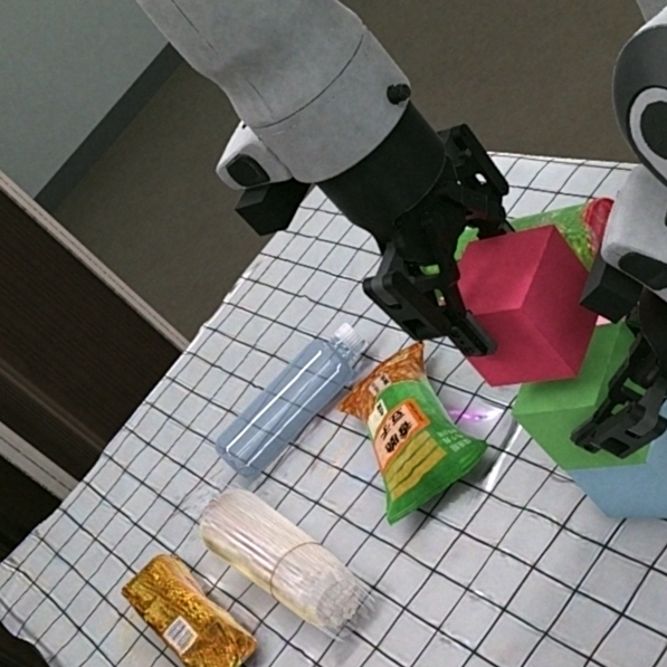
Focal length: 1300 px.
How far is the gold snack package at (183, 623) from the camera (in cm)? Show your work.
Real size ≈ 5.6 cm
Opposite edges: (164, 642), (209, 600)
Size in the image = √((209 − 164)² + (642 − 600)²) = 62 px
Depth = focal length × real size / size in the image = 1300 × 5.6 / 62 = 117.4 cm
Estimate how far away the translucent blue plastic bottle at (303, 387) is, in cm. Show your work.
Real size ≈ 16.2 cm
Opposite edges: (229, 465), (345, 344)
Size in the image = √((345 − 229)² + (465 − 344)²) = 168 px
Depth = focal length × real size / size in the image = 1300 × 16.2 / 168 = 125.4 cm
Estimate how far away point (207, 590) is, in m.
1.221
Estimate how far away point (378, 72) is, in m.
0.721
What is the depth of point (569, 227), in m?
1.110
